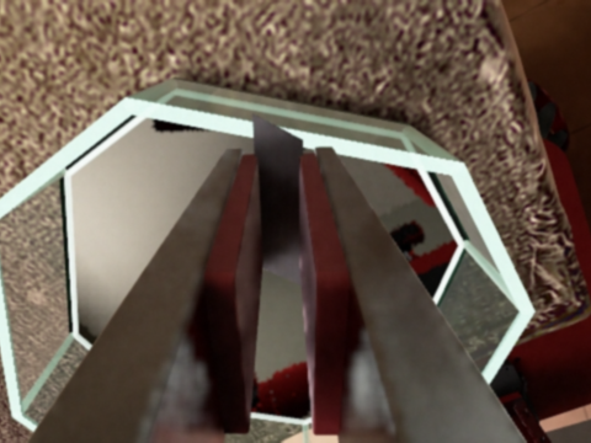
1. Estimate how far from the lens the thin grey blade at column 277, row 256 is.
Measured from the camera, the thin grey blade at column 277, row 256 is 79 mm away.
2. The surface at column 418, row 83 is how far from the camera?
The surface at column 418, row 83 is at a depth of 114 mm.
3. Guess how far the surface at column 260, row 155 is from the lens.
From the viewpoint of this photo, the surface at column 260, row 155 is 70 mm away.
4. the depth at the surface at column 394, row 303?
The distance from the camera to the surface at column 394, row 303 is 31 mm.
5. Report the depth value at the surface at column 31, row 131.
From where the picture was taken, the surface at column 31, row 131 is about 114 mm away.
